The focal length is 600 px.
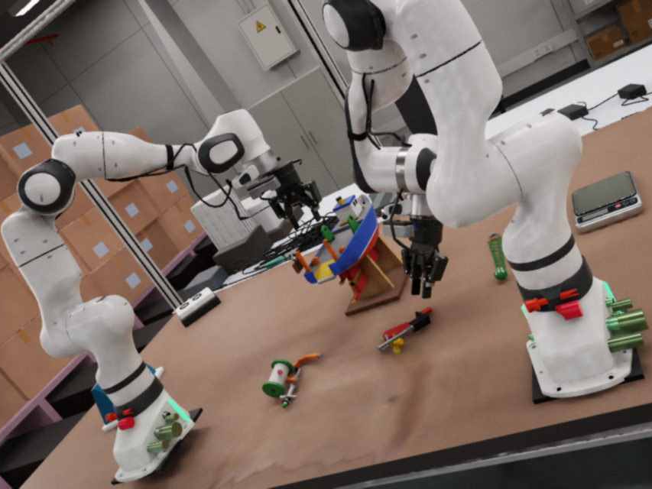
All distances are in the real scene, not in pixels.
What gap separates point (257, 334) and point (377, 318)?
50.9 centimetres

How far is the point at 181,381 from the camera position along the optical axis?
74.53 inches

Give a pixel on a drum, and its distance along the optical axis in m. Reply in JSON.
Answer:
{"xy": [282, 370], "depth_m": 1.453}

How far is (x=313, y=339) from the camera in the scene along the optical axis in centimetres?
162.4

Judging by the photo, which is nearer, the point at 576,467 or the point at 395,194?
the point at 576,467

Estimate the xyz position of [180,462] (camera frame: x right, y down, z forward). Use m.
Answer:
(-0.349, 0.522, 1.438)

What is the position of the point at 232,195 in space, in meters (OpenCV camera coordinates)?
(-0.414, -0.216, 2.666)

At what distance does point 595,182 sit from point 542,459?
33.92 inches

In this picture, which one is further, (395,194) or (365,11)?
(395,194)

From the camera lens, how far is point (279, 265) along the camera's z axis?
243.6 cm

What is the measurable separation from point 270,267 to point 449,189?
5.355 feet

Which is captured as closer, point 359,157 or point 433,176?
point 433,176

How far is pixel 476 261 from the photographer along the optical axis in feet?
4.898

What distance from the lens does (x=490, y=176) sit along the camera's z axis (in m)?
0.877

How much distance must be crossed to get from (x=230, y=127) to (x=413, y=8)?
0.741m

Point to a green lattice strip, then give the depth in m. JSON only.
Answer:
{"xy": [501, 273], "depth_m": 1.324}

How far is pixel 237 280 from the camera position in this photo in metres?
2.587

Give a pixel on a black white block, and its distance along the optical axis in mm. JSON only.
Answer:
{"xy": [191, 315], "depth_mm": 2366}

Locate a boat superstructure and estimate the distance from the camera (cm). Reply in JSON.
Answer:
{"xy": [342, 211], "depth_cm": 163.3}

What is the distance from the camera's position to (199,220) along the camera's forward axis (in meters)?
2.677

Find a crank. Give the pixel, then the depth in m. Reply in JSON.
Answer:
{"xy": [420, 318], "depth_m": 1.347}

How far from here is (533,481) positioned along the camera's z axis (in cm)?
173.6

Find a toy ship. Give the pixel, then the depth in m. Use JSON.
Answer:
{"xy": [371, 275], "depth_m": 1.589}
